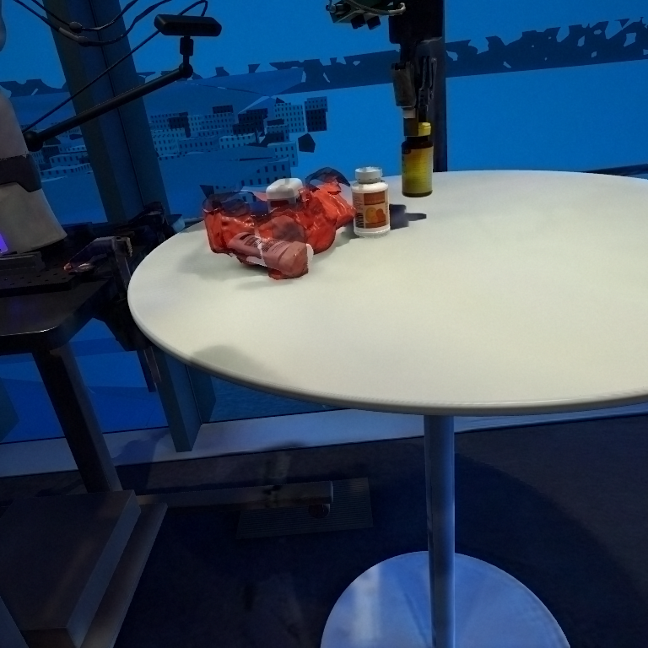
1. camera to pixel 2,252 longer than camera to the red plastic bag located at 316,224? Return JSON.
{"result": true}
2. How far is the red plastic bag located at 316,224 located from the white bottle located at 370,199? Measure in centimetres. Return JSON.
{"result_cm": 11.3}
3. Check which of pixel 375,303 and the white bottle located at 370,199 is farther from the camera. Return JSON.
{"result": "white bottle located at 370,199"}
4. Tell me the distance between the camera and the dark bottle located at 418,149. Measure in centimetres. Return JSON.
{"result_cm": 78.5}
5. Between the dark bottle located at 418,149 and pixel 375,303, how far is it? Measure in centimetres. Return JSON.
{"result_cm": 34.1}
6. What's the distance to pixel 493,317 from the camera position? Measure in centimetres. Return JSON.
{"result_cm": 50.5}
7. Work out how far pixel 484,384 is from the camera's viewpoint. Measure in centimetres. Return JSON.
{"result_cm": 40.4}
